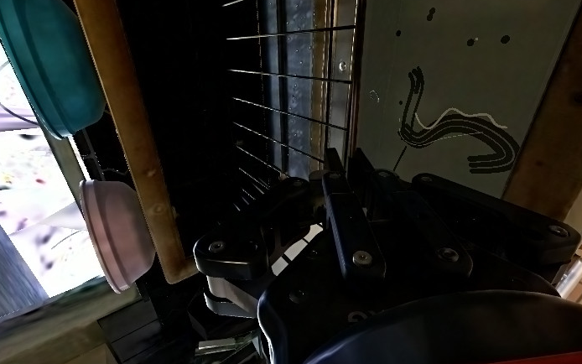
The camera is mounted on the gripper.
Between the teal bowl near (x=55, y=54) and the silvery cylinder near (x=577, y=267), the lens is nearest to the teal bowl.
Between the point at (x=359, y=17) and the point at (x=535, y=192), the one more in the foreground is the point at (x=359, y=17).
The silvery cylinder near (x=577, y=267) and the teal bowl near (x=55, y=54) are 555 millimetres apart.
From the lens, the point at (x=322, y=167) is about 308 millimetres away.
